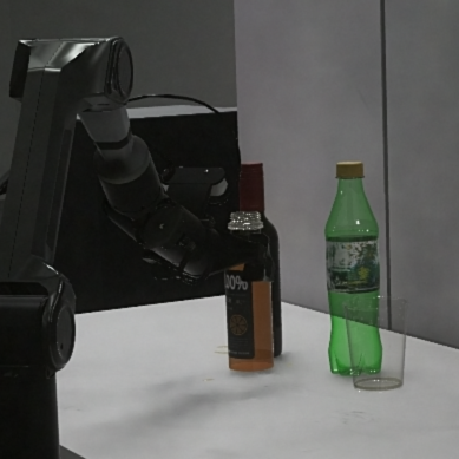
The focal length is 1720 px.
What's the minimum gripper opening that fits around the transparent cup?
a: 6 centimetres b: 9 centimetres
a
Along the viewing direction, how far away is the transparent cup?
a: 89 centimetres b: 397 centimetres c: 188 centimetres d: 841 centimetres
c
